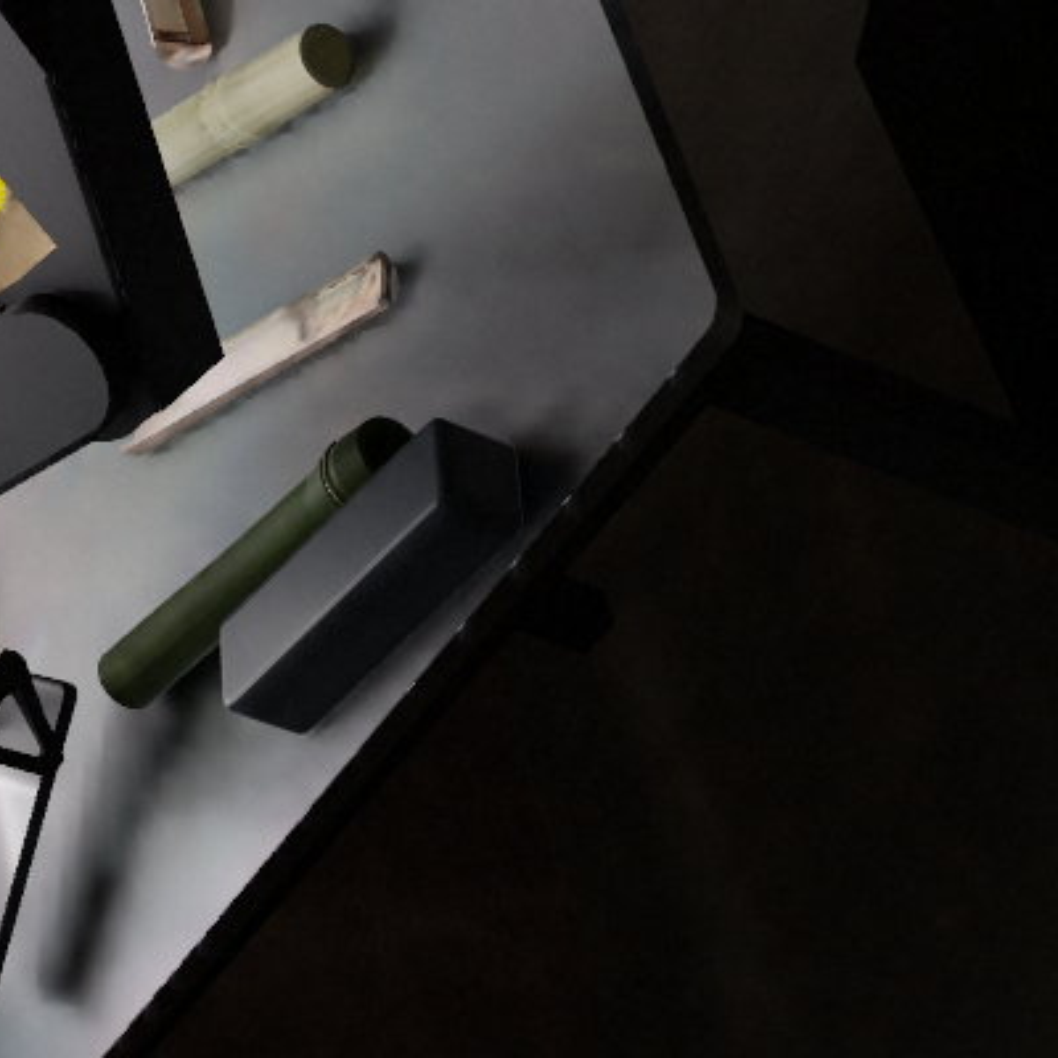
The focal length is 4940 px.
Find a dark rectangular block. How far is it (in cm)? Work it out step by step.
Location: (302, 630)
Endpoints: (232, 711), (507, 444)
Apparent size = √((507 − 232)² + (711 − 444)²) = 383 px
Actual size ≈ 21.7 cm
Depth = focal length × actual size / apparent size = 4940 × 21.7 / 383 = 279.9 cm
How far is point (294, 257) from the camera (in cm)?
288.6
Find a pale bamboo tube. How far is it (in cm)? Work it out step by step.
Location: (265, 83)
Endpoints: (235, 66), (270, 132)
Apparent size = √((270 − 235)² + (132 − 66)²) = 75 px
Actual size ≈ 4.4 cm
Depth = focal length × actual size / apparent size = 4940 × 4.4 / 75 = 289.8 cm
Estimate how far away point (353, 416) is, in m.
2.776
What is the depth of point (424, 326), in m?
2.741
